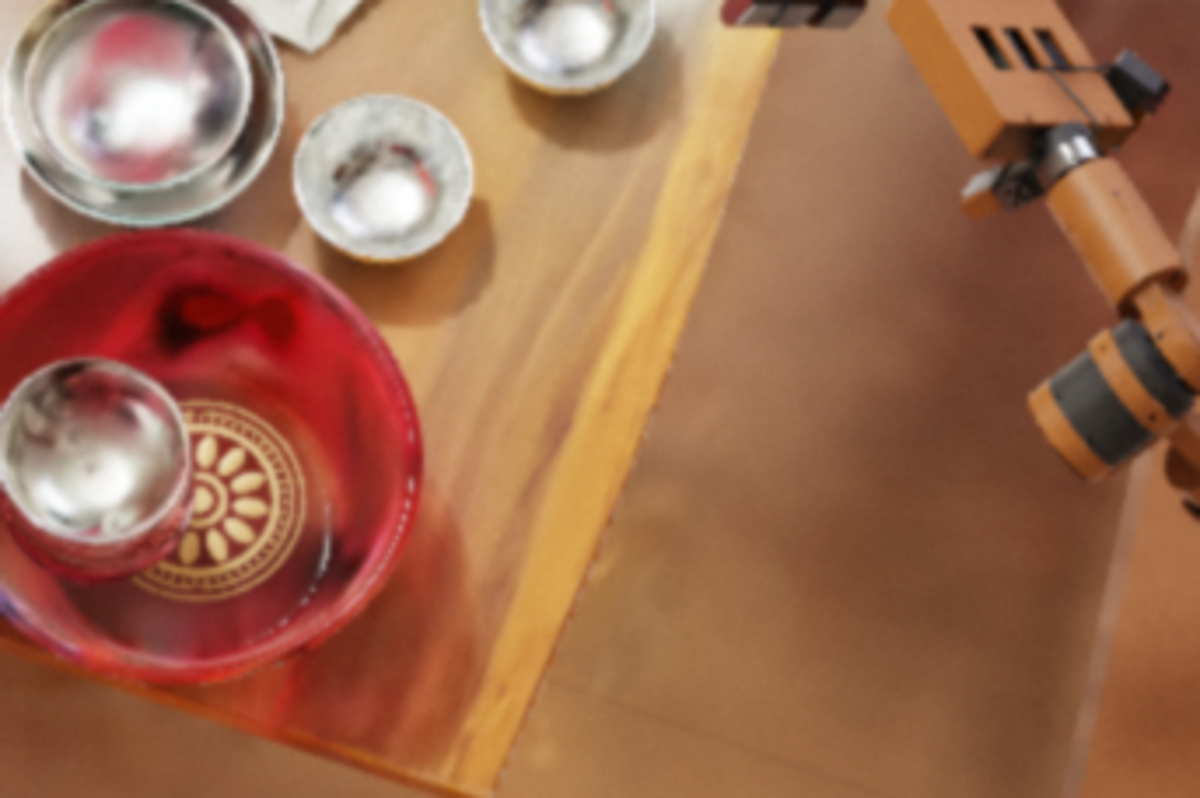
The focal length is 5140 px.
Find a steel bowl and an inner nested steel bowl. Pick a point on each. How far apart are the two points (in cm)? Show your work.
Steel bowl: at (572, 12), depth ≈ 351.4 cm
Inner nested steel bowl: at (166, 124), depth ≈ 344.1 cm
Gap in the image plane ≈ 27.8 cm
Depth gap = 351.4 - 344.1 = 7.3 cm
Straight-line distance = √(gap in the image plane² + depth gap²) = √(27.8² + 7.3²) = 28.7 cm
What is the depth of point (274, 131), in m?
3.398
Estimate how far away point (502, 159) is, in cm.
347.7
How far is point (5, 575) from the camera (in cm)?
322.8
